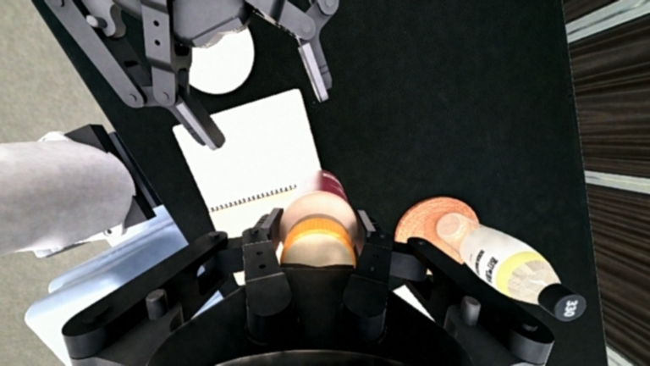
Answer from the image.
> Along the line the hand is pointing, how far ahead of the fingertips does the clear bottle @ (x=476, y=240) lie in cm? Roughly is fine. Just the number.
10
> Which vertical way does the arm shift, in its camera's picture, to aim straight at the clear bottle @ (x=476, y=240)?
down
> Do you need to move left to be aligned with the clear bottle @ (x=476, y=240)?
nope
